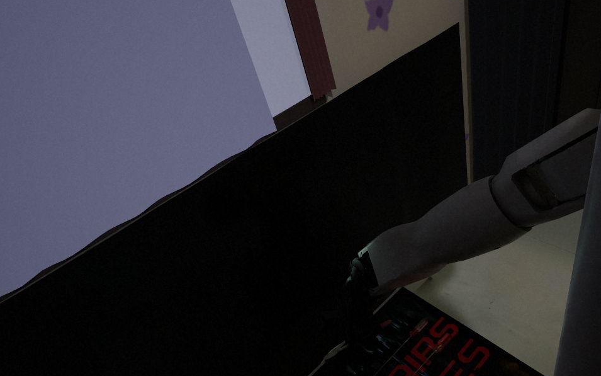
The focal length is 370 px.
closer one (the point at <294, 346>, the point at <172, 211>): point at <172, 211>
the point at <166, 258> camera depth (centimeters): 66
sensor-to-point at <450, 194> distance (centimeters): 119
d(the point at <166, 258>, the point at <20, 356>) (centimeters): 25
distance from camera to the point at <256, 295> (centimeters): 82
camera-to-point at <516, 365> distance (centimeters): 78
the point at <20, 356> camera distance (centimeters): 57
